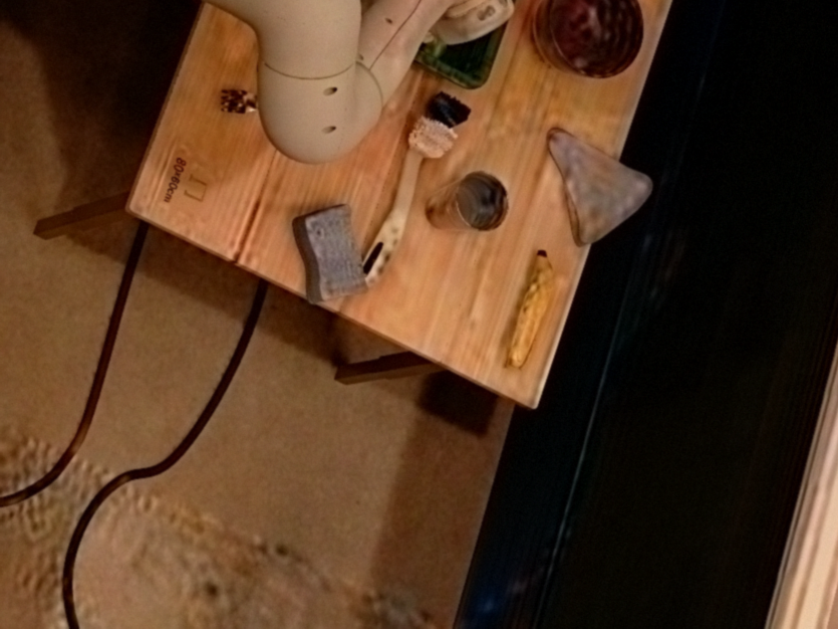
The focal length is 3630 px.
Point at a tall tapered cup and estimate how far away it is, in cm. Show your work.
Position in the image: (490, 204)
Opposite edges: (466, 176), (466, 230)
Span in pixels = 230 − 176 = 54 px
Actual span ≈ 6.9 cm
Depth = focal length × actual span / span in pixels = 3630 × 6.9 / 54 = 463.8 cm
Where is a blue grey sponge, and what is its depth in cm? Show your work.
Position in the image: (331, 277)
Opposite edges: (319, 209), (338, 297)
Span in pixels = √((338 − 319)² + (297 − 209)²) = 90 px
Actual span ≈ 10.8 cm
Depth = focal length × actual span / span in pixels = 3630 × 10.8 / 90 = 435.6 cm
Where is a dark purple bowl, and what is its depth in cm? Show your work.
Position in the image: (578, 48)
Opposite edges: (533, 32), (643, 32)
Span in pixels = 643 − 533 = 110 px
Actual span ≈ 14.1 cm
Depth = focal length × actual span / span in pixels = 3630 × 14.1 / 110 = 465.3 cm
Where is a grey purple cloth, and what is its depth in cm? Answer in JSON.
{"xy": [594, 187], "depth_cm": 458.7}
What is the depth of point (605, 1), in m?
4.59
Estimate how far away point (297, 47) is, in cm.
365.3
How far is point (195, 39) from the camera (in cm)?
433.1
